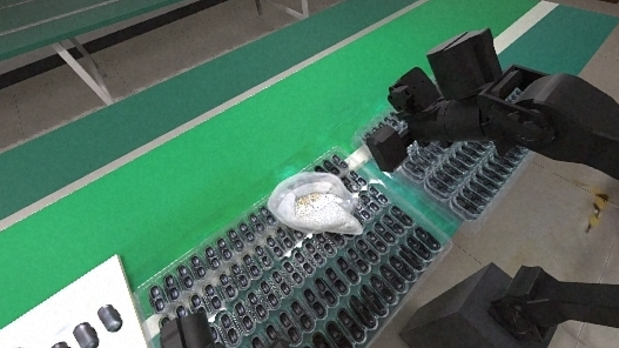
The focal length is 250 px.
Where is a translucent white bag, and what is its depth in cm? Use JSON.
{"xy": [335, 213], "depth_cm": 59.8}
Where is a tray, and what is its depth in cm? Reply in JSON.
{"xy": [441, 201], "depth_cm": 62.2}
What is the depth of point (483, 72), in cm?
27.4
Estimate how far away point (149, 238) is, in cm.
64.8
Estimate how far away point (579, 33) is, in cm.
113.8
